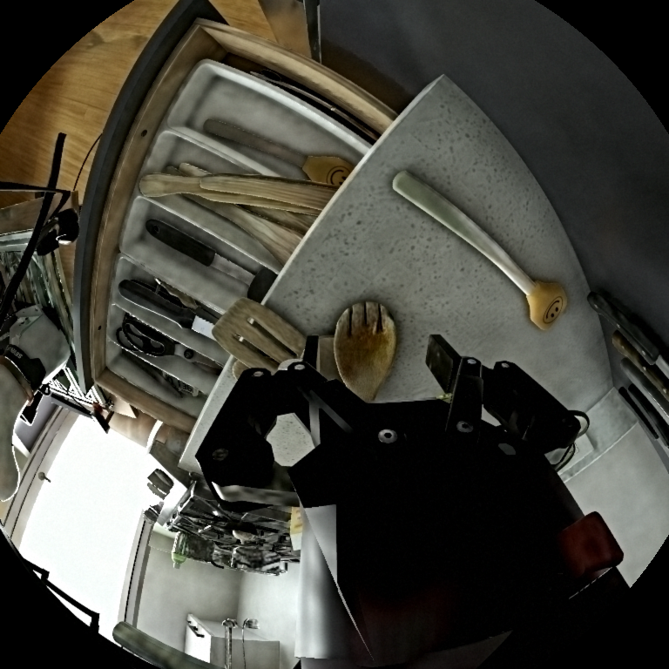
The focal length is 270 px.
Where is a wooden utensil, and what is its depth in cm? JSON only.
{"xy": [366, 374], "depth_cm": 25.5}
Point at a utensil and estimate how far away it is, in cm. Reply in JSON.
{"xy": [543, 299], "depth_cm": 21.5}
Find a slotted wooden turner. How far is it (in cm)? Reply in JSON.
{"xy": [222, 332], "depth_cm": 21.6}
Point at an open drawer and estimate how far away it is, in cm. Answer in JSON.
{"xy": [136, 125], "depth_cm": 16.8}
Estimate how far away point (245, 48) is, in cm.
16.0
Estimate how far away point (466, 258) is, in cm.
20.4
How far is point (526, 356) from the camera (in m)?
0.273
